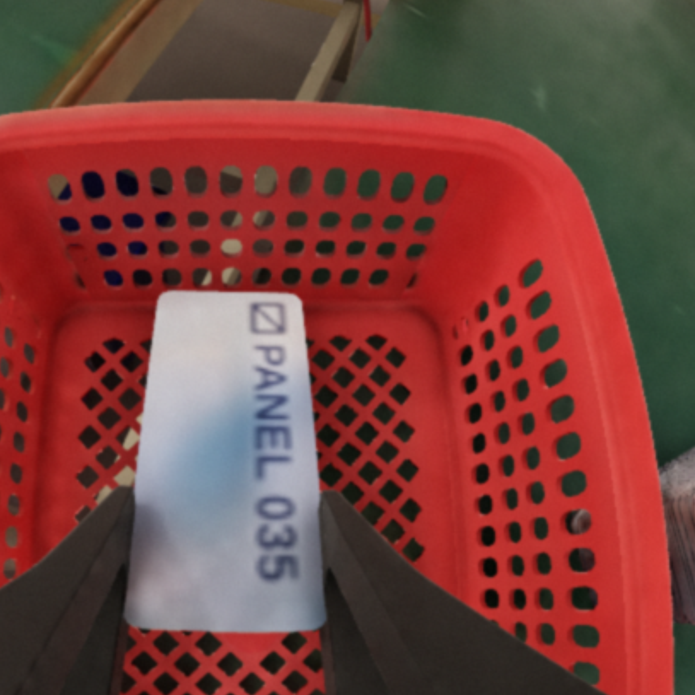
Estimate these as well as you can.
Say the depth of the white-blue panel at (236, 485). Reply in plain English.

4.3 inches, roughly.

Which sits further from the lens, pixel (207, 31) or pixel (12, 550)? Reply in plain English.

Pixel (207, 31) is further away.

What's the depth of the small red basket at (480, 222) in this frame? Reply in plain English.

Roughly 5.8 inches.

From the camera's point of view, is pixel (576, 128) or pixel (589, 407) farther away? Reply in plain English.

Pixel (576, 128), by depth.

